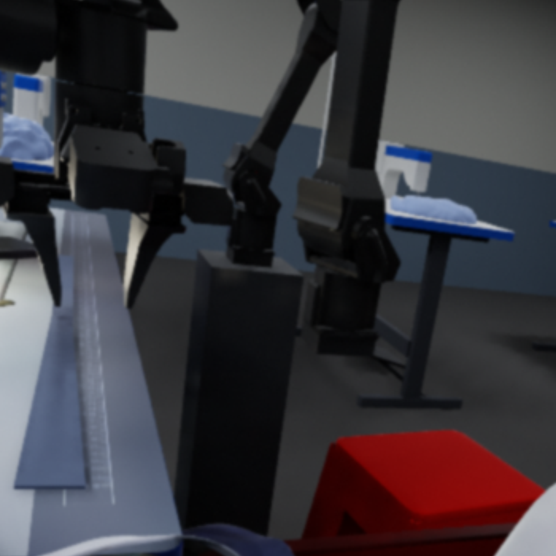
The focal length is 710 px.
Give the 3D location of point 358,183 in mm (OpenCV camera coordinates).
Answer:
(76, -85, 665)

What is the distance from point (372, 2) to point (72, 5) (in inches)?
10.22

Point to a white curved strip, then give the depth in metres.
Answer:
(102, 545), 0.313 metres

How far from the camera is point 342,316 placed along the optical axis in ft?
2.30

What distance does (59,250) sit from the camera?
101.9cm

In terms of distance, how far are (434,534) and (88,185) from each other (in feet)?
1.57

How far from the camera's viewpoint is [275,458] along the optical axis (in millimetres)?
1163

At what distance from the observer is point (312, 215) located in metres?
0.68

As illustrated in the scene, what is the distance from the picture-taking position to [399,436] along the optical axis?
4.160ft

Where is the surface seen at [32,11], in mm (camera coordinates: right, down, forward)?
(-141, -154, 474)

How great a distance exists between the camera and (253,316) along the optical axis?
1.10 metres

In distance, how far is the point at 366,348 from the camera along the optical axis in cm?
71.3

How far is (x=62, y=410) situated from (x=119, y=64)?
231 mm

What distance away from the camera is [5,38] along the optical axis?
1.540 ft

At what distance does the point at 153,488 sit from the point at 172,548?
61 mm
